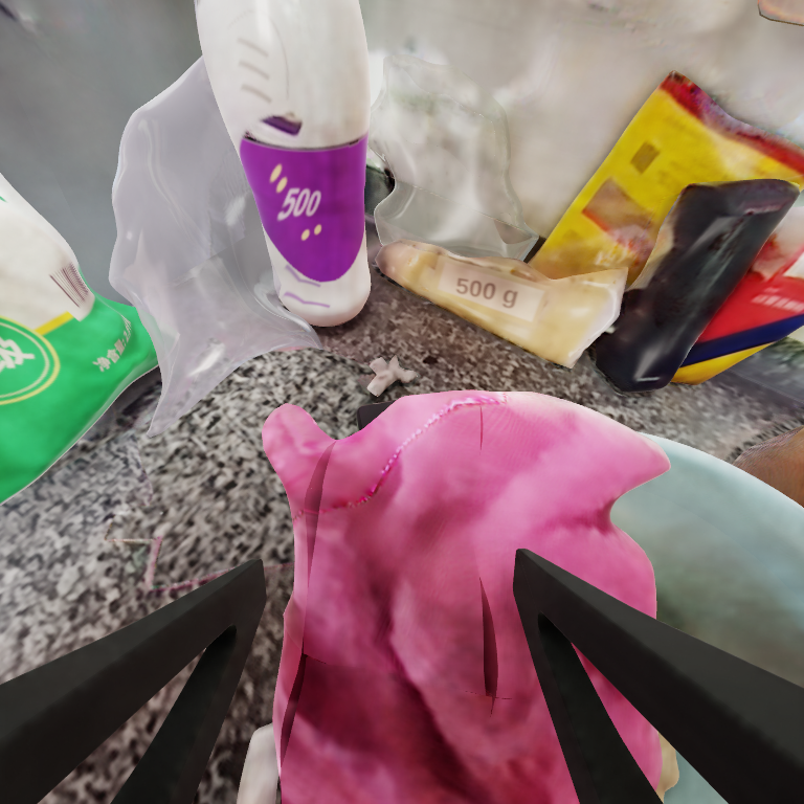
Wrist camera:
Seen from the gripper's frame, the fingertips reach the clear plastic bag near column 228, row 314 by moving 12.6 cm left, 8.2 cm up and 16.0 cm forward.
Along the gripper's own axes, the pale yellow food packet near column 565, row 304 is offset from the fingertips by 17.6 cm right, 10.0 cm up and 25.5 cm forward.
I can touch the crumpled clear bag near column 414, row 135 with my fingertips by moving 1.6 cm right, 27.2 cm up and 28.8 cm forward.
The axial distance from the jaws to the white bottle near column 295, row 137 is 13.2 cm.
